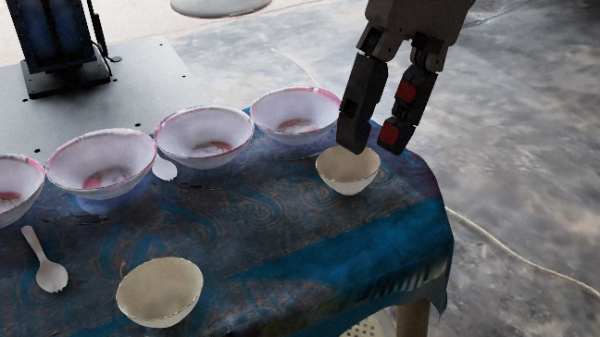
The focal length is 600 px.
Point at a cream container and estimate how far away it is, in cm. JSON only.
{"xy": [137, 296], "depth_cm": 72.0}
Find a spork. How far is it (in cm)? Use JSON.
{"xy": [45, 278], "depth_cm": 77.3}
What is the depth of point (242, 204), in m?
0.902
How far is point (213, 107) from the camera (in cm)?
103.7
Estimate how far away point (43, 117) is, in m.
1.244
